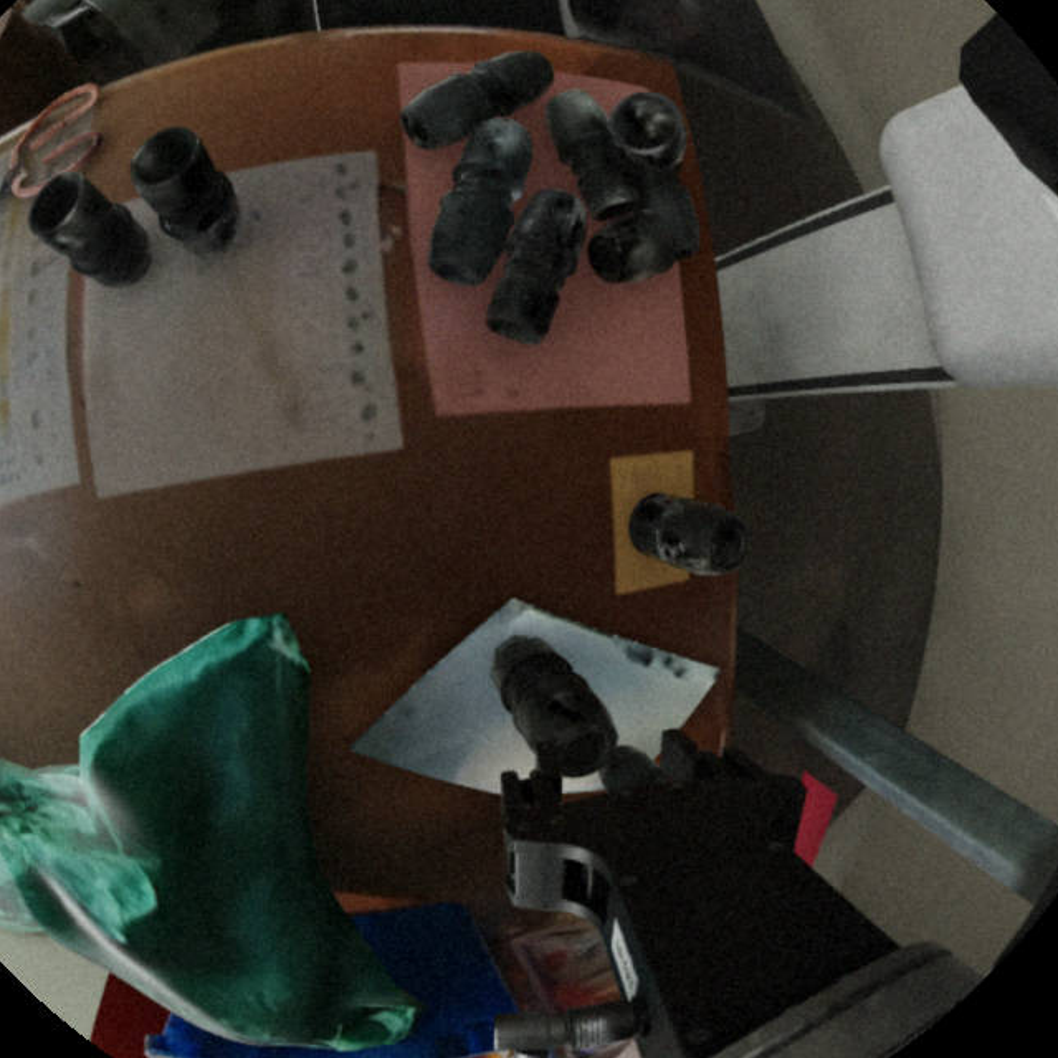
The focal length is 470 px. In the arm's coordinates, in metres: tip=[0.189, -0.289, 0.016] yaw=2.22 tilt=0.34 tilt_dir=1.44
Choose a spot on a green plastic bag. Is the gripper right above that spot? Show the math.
Green plastic bag: at (257, 949)
Spot straight below the gripper: (574, 715)
Error right in the picture: about -0.187 m
Error up in the picture: about -0.159 m
Picture right, in the arm's axes = (cos(yaw), sin(yaw)) = (cos(2.22), sin(2.22)) = (-0.605, 0.797)
Picture up, in the arm's axes = (-sin(yaw), cos(yaw)) = (-0.797, -0.605)
Move = error right * picture right + error up * picture up = -0.187 * (-0.605, 0.797) + (-0.159) * (-0.797, -0.605) = (0.240, -0.053) m
Target = tip + move = (0.189, -0.289) + (0.240, -0.053) = (0.429, -0.342) m
Distance to move = sqrt(0.240^2 + (-0.053)^2) = 0.246 m
Lined up (within 0.02 m)? 0.246 >= 0.02, so no
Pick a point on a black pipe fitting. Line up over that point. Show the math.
Black pipe fitting: at (552, 258)
Spot straight below the gripper: (574, 715)
Error right in the picture: about 0.018 m (as if seen from straight overhead; perspective puts the point's pixel left of the landing spot)
Error up in the picture: about 0.232 m
Picture right, in the arm's axes = (cos(yaw), sin(yaw)) = (cos(2.22), sin(2.22)) = (-0.605, 0.797)
Picture up, in the arm's axes = (-sin(yaw), cos(yaw)) = (-0.797, -0.605)
Move = error right * picture right + error up * picture up = 0.018 * (-0.605, 0.797) + 0.232 * (-0.797, -0.605) = (-0.196, -0.126) m
Target = tip + move = (0.189, -0.289) + (-0.196, -0.126) = (-0.007, -0.415) m
Distance to move = sqrt((-0.196)^2 + (-0.126)^2) = 0.233 m
Lined up before the move (within 0.02 m)? 0.233 >= 0.02, so no
